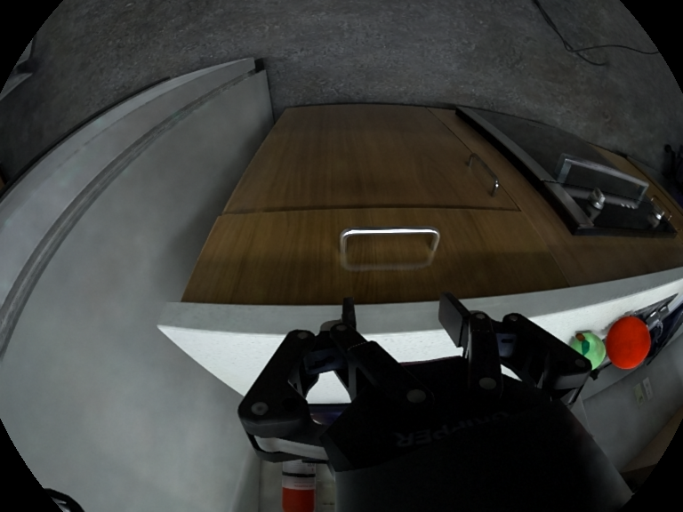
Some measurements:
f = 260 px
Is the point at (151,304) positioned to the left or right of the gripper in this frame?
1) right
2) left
2
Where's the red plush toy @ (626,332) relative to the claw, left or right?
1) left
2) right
2
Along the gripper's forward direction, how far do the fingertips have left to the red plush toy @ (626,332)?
18 mm
